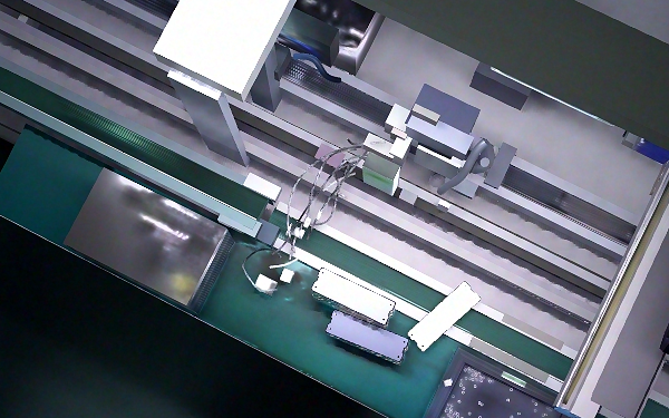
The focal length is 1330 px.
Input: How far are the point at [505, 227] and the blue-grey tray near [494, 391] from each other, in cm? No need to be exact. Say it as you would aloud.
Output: Thirty-nine centimetres.
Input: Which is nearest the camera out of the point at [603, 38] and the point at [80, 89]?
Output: The point at [603, 38].
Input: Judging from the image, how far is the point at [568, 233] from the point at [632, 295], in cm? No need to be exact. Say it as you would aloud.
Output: Thirty-nine centimetres.
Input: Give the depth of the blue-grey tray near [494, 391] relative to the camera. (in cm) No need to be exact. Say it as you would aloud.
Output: Two hundred seventy-five centimetres.
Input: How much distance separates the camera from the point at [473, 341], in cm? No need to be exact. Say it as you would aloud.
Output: Two hundred seventy-five centimetres.
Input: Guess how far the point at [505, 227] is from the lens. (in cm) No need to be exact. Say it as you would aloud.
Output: Two hundred ninety-five centimetres.
